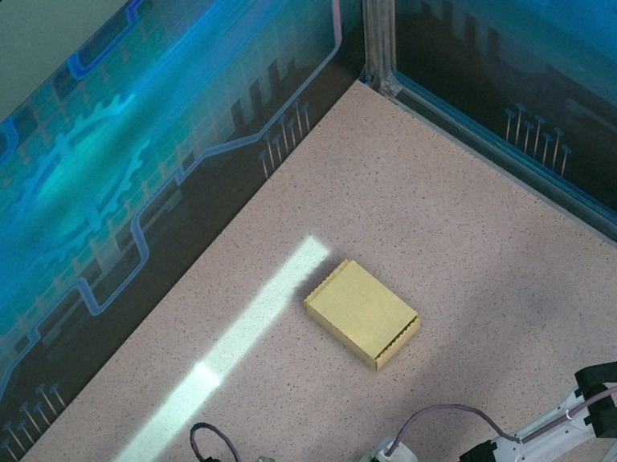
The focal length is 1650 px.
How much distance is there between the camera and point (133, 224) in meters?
2.401

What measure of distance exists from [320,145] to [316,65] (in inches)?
6.87

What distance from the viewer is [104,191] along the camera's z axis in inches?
89.17

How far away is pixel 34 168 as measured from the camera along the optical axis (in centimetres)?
207.0

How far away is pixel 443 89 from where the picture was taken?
274.5cm

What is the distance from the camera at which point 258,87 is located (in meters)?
2.485

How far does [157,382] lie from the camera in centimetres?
258.1

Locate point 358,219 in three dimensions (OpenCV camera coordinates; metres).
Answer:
(0.082, -0.019, 2.681)

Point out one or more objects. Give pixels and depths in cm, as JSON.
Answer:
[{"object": "yellow cardboard box", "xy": [346, 296], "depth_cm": 257.9}]

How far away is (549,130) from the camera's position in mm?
2603

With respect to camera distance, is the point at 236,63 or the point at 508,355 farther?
the point at 508,355

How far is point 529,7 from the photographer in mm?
2354

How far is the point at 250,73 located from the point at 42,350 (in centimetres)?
50.6

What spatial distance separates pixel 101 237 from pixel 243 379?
37.7 cm

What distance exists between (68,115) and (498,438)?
71.1 centimetres

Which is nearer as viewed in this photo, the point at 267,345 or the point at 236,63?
the point at 236,63

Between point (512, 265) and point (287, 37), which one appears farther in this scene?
point (512, 265)

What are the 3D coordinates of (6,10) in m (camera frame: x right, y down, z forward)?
(-0.326, -0.238, 1.779)
